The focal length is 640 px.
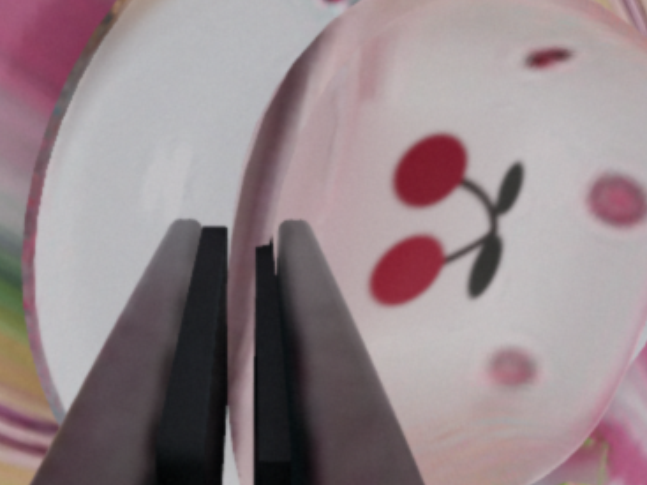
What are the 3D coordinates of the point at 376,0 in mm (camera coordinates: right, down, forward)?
(7, -28, 71)

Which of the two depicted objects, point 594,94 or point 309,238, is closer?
point 309,238

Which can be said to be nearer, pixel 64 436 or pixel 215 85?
pixel 64 436

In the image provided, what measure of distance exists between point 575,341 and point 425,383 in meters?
0.045

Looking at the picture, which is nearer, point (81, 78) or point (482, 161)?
point (81, 78)

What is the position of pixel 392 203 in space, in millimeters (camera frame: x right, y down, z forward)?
(13, -8, 123)

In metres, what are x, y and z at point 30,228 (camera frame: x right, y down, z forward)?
(-0.044, -0.003, 0.090)

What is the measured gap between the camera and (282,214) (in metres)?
0.102

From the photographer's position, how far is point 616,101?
5.36 inches

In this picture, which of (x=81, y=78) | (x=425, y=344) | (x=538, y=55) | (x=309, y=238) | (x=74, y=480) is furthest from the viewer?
(x=425, y=344)

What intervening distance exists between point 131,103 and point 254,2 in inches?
1.24

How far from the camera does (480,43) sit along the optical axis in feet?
0.359

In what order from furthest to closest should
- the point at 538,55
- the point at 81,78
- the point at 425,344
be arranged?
the point at 425,344, the point at 538,55, the point at 81,78

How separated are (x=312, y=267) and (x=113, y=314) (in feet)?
0.223

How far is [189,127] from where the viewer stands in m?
0.120

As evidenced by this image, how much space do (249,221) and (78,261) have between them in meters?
0.051

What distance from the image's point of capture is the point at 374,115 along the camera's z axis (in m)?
0.113

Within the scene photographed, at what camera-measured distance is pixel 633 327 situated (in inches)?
5.80

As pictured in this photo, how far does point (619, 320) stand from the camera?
0.489ft

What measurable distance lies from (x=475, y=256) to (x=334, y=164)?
4.9cm

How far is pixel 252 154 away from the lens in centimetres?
6.9

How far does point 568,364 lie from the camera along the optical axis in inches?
6.11

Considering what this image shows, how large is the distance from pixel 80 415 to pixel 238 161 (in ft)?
0.323
